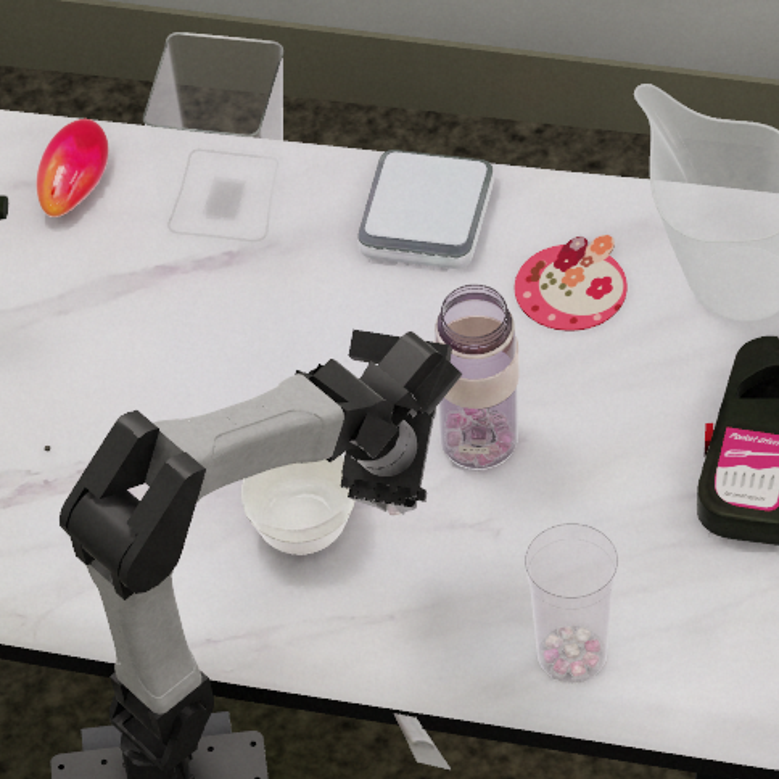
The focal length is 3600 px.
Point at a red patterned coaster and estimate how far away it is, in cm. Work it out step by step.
Position in the image: (573, 290)
Edge pixels: (518, 303), (622, 269)
Span in pixels = √((622 − 518)² + (303 − 269)²) = 109 px
Actual span ≈ 11.4 cm
Distance = focal length × actual span ÷ span in pixels = 3600 × 11.4 ÷ 109 = 376.5 cm
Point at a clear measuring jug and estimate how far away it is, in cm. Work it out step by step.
Position in the image: (723, 243)
Edge pixels: (714, 117), (757, 320)
Span in pixels = √((757 − 714)² + (320 − 117)²) = 208 px
Actual span ≈ 20.7 cm
Distance = focal length × actual span ÷ span in pixels = 3600 × 20.7 ÷ 208 = 358.3 cm
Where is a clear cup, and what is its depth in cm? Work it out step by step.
Position in the image: (564, 601)
Edge pixels: (531, 603), (611, 603)
Span in pixels = 611 − 531 = 80 px
Actual span ≈ 7.3 cm
Distance = focal length × actual span ÷ span in pixels = 3600 × 7.3 ÷ 80 = 328.5 cm
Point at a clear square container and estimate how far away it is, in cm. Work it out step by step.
Position in the image: (210, 124)
Edge pixels: (203, 241), (222, 37)
Span in pixels = √((222 − 203)² + (241 − 37)²) = 205 px
Actual span ≈ 21.0 cm
Distance = focal length × actual span ÷ span in pixels = 3600 × 21.0 ÷ 205 = 368.8 cm
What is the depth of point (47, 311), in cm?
369.1
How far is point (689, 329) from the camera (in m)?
3.631
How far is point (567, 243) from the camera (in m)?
3.702
